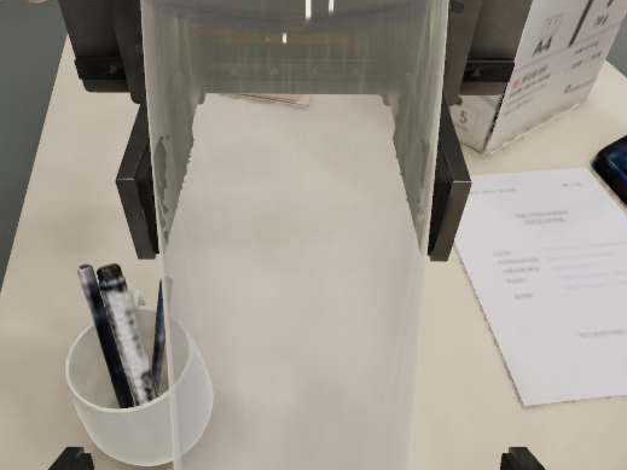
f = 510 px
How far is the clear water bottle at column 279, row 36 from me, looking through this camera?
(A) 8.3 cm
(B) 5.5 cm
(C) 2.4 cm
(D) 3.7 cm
(A) 8.3 cm
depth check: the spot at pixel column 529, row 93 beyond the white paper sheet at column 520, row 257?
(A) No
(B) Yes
(B) Yes
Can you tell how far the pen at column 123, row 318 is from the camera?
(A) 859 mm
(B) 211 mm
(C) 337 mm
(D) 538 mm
(C) 337 mm
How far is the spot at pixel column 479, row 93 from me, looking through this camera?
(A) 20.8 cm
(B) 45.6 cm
(A) 20.8 cm
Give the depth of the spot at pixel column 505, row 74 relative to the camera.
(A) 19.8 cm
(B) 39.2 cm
(A) 19.8 cm
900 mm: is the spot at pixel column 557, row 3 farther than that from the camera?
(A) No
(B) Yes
(A) No
